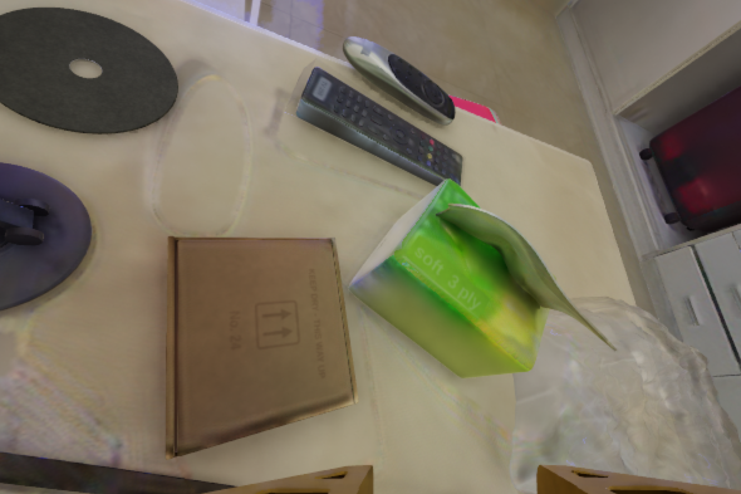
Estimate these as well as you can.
Should the TCP slide left or right to align with the brown cardboard box seen at (241, 337)?
Answer: left
From the TCP, which is closer: the long thin strip seen at (162, 488) or the green tissue pack seen at (472, 272)?
Answer: green tissue pack
Tell me the along-axis distance from the gripper's tips to the black remote seen at (352, 113). Answer in centimeters.
Answer: 23.0
Along the approach direction, how far must the gripper still advance to reach the brown cardboard box seen at (241, 337)? Answer in centimeters.
Answer: 11.4
The point at (37, 297) sits on which side of the fingers, left or right?
Answer: left
How far is the dark grey grinding disc seen at (52, 93) beyond where the jaws currently end, along the gripper axis? Answer in centimeters.
Answer: 13.9
